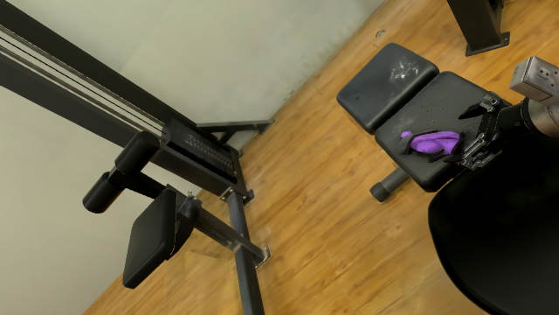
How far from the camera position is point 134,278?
1.01m

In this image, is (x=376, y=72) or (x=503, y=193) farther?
(x=376, y=72)

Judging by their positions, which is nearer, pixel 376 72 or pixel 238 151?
pixel 376 72

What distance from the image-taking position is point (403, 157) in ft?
2.30

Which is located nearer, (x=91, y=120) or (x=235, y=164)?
(x=91, y=120)

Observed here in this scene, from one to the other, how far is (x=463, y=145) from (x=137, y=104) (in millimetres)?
1694

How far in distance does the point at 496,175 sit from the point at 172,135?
147.9cm

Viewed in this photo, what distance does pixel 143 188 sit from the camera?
123.9cm

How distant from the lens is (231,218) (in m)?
1.60

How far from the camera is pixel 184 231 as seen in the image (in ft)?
3.92

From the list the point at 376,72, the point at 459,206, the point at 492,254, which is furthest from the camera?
the point at 376,72

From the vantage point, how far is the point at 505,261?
48.2cm

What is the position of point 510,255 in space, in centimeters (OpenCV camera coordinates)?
(36.4, 15.5, 48.1)

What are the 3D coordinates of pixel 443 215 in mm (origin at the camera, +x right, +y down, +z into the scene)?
(315, 112, 587)

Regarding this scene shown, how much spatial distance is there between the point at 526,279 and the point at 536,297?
2.6cm

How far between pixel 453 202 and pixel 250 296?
919mm

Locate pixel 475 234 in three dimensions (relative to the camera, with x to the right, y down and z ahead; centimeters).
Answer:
(34.1, 13.4, 53.0)

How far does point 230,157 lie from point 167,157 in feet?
1.75

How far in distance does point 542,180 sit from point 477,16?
85.7 centimetres

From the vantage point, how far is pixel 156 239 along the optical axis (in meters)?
1.00

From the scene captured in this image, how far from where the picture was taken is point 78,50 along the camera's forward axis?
5.116 feet

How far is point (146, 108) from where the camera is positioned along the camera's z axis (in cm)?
180.7

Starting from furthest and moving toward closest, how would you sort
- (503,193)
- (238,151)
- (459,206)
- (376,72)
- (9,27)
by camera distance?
(238,151), (9,27), (376,72), (459,206), (503,193)
